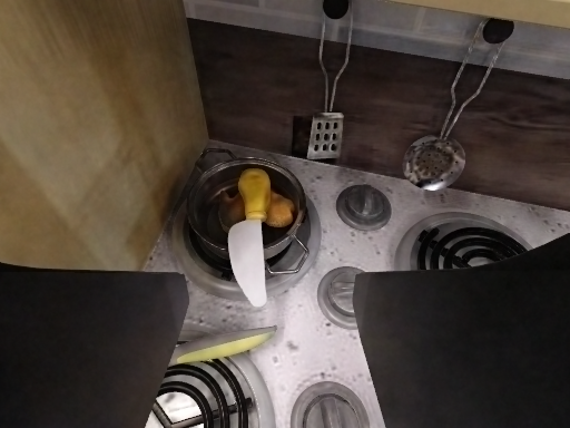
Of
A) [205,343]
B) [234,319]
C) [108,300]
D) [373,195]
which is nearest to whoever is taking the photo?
[108,300]

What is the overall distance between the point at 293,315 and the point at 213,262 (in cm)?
7.8

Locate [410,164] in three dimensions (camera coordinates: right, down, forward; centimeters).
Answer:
(11.6, -4.6, 33.1)

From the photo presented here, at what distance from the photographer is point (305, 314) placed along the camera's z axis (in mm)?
288

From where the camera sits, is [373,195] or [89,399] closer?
[89,399]

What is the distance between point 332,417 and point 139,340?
0.19 meters

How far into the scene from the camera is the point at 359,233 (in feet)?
1.10

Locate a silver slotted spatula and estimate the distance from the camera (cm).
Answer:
(320, 153), 33.8 cm

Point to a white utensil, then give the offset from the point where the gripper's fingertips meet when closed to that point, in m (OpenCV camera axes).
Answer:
(248, 241), offset (-0.023, -0.002, 0.157)

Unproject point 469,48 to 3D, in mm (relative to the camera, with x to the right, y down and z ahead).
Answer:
(128, -115, 248)

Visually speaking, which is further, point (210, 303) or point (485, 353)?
point (210, 303)

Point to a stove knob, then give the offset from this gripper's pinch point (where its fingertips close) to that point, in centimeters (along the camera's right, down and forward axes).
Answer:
(369, 202), offset (8.2, -3.3, 22.0)

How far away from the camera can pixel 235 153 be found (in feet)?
1.27

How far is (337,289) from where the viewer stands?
28.1 cm

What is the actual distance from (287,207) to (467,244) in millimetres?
159

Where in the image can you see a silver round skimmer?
[410, 166]

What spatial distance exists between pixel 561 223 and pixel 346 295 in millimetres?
236

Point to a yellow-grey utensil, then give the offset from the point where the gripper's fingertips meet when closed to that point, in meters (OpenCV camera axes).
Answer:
(214,347), offset (-0.043, 0.067, 0.129)

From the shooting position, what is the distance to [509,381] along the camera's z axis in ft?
0.12

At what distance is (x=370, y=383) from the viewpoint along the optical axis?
260 mm

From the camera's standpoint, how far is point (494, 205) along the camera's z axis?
0.36 meters

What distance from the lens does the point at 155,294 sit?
0.274 feet
